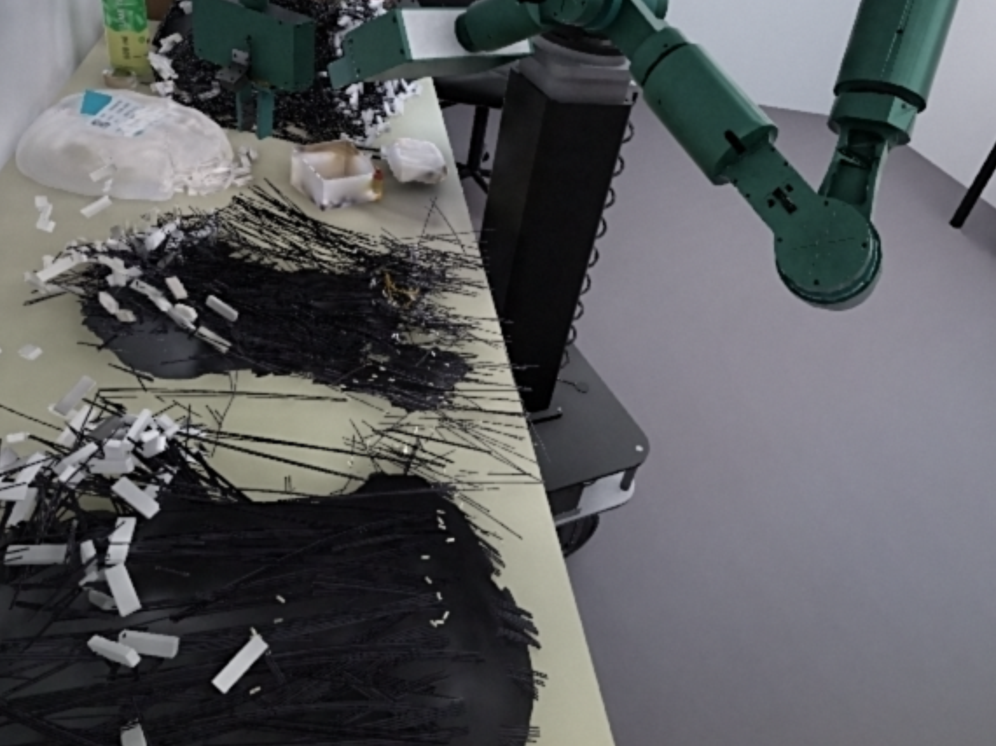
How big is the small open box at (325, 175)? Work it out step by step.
Actual size: about 12.3 cm
Opposite edges: (291, 181), (377, 167)
Size in pixels = sqrt((377 - 291)^2 + (181 - 167)^2) = 87 px
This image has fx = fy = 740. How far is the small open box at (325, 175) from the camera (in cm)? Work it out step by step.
Distance from the camera = focal length * actual size / size in pixels = 740 * 12.3 / 87 = 104.6 cm
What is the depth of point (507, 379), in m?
0.84
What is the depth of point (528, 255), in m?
1.10
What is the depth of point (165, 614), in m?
0.46
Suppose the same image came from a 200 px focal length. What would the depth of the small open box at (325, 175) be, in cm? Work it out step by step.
Distance from the camera = focal length * actual size / size in pixels = 200 * 12.3 / 87 = 28.3 cm
